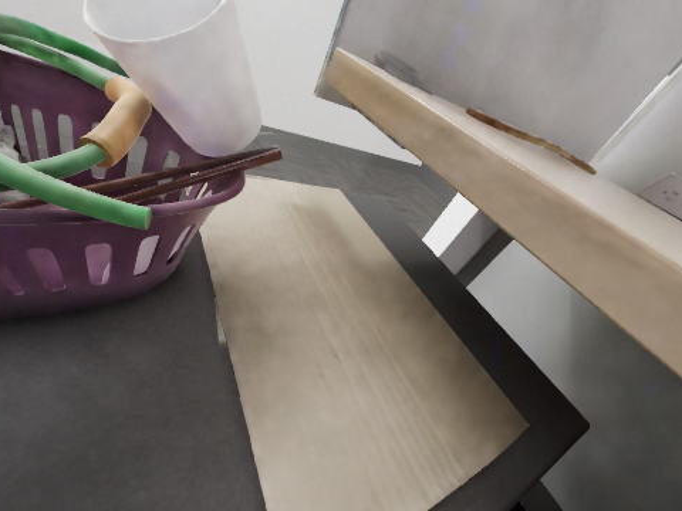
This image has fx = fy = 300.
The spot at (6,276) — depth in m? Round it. 0.16 m
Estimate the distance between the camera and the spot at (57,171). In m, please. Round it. 0.12 m
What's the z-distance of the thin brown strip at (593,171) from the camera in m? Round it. 0.44 m
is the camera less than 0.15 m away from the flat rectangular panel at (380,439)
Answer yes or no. no
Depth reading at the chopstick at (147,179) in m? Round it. 0.18 m
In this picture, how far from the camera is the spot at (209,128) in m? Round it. 0.18 m
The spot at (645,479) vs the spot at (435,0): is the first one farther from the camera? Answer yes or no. yes
